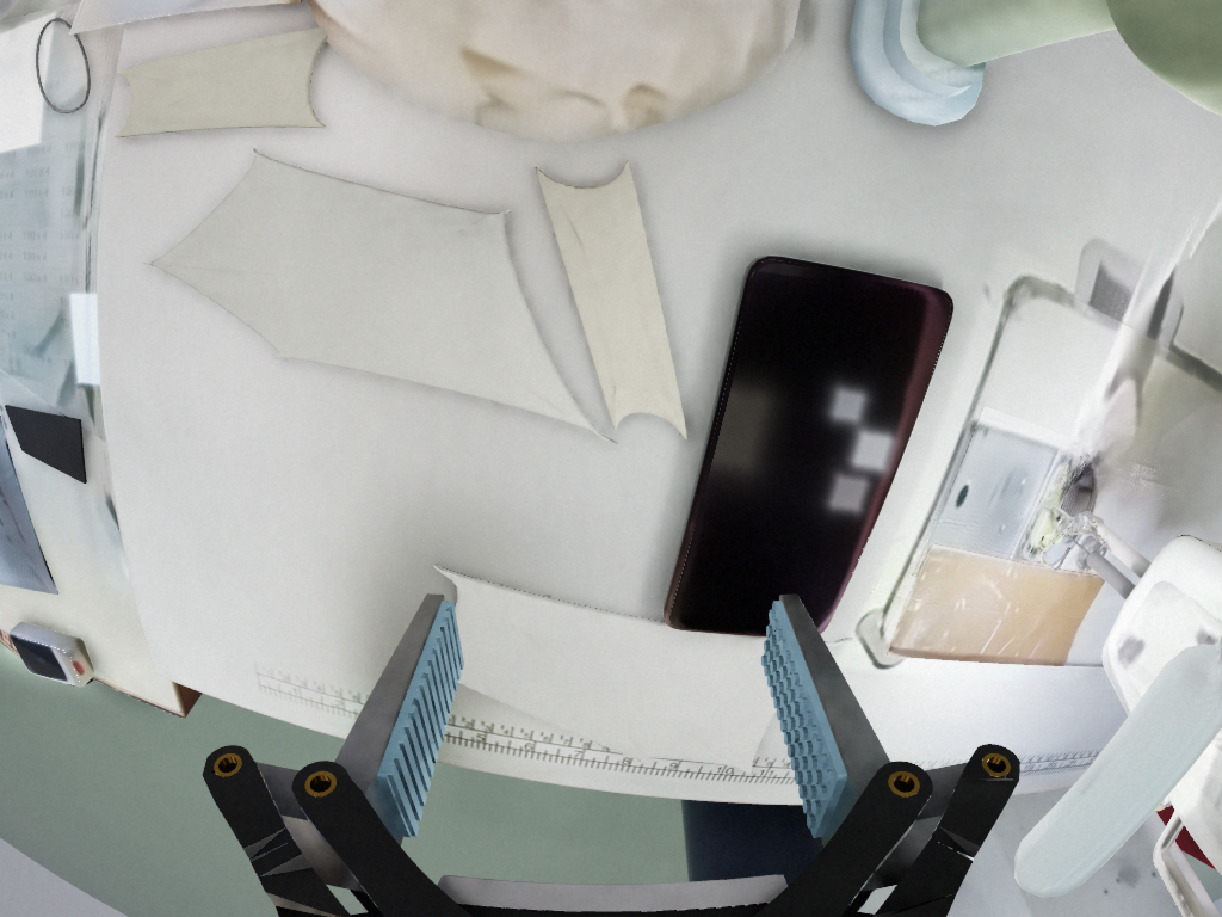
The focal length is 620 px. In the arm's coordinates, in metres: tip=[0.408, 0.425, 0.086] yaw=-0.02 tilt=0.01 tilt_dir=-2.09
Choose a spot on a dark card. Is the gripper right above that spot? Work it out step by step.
Dark card: pixel (56, 431)
Going straight down, the gripper lands at: (612, 496)
Gap right in the picture: about -0.303 m
Gap up in the picture: about 0.023 m
Picture right, in the arm's axes = (cos(yaw), sin(yaw)) = (cos(-0.02), sin(-0.02)) = (1.000, -0.020)
Picture up, in the arm's axes = (-sin(yaw), cos(yaw)) = (0.020, 1.000)
Move = gap right * picture right + gap up * picture up = -0.303 * (1.000, -0.020) + 0.023 * (0.020, 1.000) = (-0.303, 0.029) m
Target = tip + move = (0.408, 0.425) + (-0.303, 0.029) = (0.105, 0.454) m
Distance to move = sqrt((-0.303)^2 + 0.029^2) = 0.304 m
Lined up (within 0.02 m)? 0.304 >= 0.02, so no
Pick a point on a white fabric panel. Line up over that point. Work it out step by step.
White fabric panel: pixel (349, 252)
Going straight down, the gripper lands at: (612, 496)
Gap right in the picture: about -0.093 m
Gap up in the picture: about 0.094 m
Picture right, in the arm's axes = (cos(yaw), sin(yaw)) = (cos(-0.02), sin(-0.02)) = (1.000, -0.020)
Picture up, in the arm's axes = (-sin(yaw), cos(yaw)) = (0.020, 1.000)
Move = gap right * picture right + gap up * picture up = -0.093 * (1.000, -0.020) + 0.094 * (0.020, 1.000) = (-0.091, 0.096) m
Target = tip + move = (0.408, 0.425) + (-0.091, 0.096) = (0.317, 0.521) m
Distance to move = sqrt((-0.091)^2 + 0.096^2) = 0.132 m
Lined up to begin with (within 0.02 m)? 0.132 >= 0.02, so no
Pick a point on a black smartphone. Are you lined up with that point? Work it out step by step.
Black smartphone: pixel (785, 480)
Going straight down, the gripper lands at: (612, 496)
Gap right in the picture: about 0.064 m
Gap up in the picture: about 0.011 m
Picture right, in the arm's axes = (cos(yaw), sin(yaw)) = (cos(-0.02), sin(-0.02)) = (1.000, -0.020)
Picture up, in the arm's axes = (-sin(yaw), cos(yaw)) = (0.020, 1.000)
Move = gap right * picture right + gap up * picture up = 0.064 * (1.000, -0.020) + 0.011 * (0.020, 1.000) = (0.064, 0.010) m
Target = tip + move = (0.408, 0.425) + (0.064, 0.010) = (0.472, 0.435) m
Distance to move = sqrt(0.064^2 + 0.010^2) = 0.065 m
Lined up (within 0.02 m)? 0.065 >= 0.02, so no
